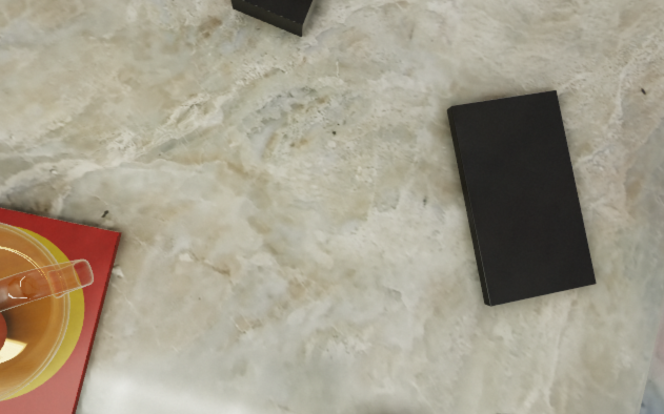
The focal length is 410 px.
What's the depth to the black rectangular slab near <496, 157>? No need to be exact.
0.29 m.
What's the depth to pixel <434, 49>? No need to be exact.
0.30 m.
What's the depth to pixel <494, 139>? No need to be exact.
0.29 m.
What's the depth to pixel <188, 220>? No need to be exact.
0.27 m.
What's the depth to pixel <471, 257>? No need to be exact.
0.29 m.
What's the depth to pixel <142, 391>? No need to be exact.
0.26 m.
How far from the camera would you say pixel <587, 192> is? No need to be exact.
0.30 m.
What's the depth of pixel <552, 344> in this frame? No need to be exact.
0.29 m.
